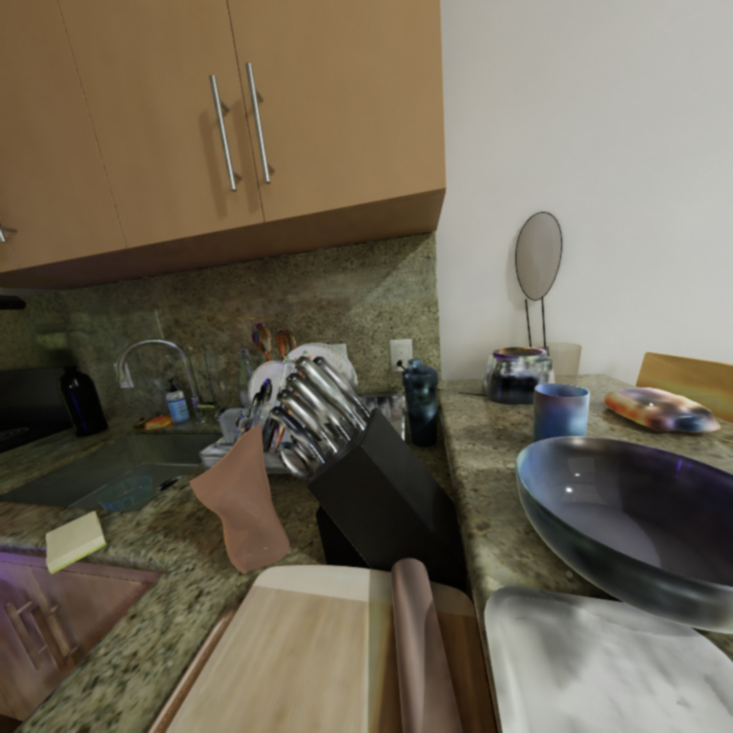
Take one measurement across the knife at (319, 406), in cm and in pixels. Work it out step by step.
Actual span ≈ 12.9 cm
Edges: (289, 374), (350, 439)
Apparent span = √((350 - 289)² + (439 - 374)²) = 89 px
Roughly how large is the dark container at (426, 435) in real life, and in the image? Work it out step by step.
Actual span ≈ 23.7 cm
Edges: (420, 358), (420, 446)
Apparent span = 446 - 358 = 88 px
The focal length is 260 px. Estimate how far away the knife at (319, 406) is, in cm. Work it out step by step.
Depth = focal length · actual span / apparent span = 260 · 12.9 / 89 = 37.7 cm
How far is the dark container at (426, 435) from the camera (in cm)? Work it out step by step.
Depth = focal length · actual span / apparent span = 260 · 23.7 / 88 = 70.0 cm
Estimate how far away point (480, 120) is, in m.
0.73
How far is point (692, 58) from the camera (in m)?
0.62
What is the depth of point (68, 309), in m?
1.14
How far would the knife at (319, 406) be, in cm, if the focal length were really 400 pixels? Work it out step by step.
Depth = focal length · actual span / apparent span = 400 · 12.9 / 89 = 58.0 cm
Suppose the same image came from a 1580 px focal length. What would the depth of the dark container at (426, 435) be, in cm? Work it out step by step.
Depth = focal length · actual span / apparent span = 1580 · 23.7 / 88 = 425.5 cm
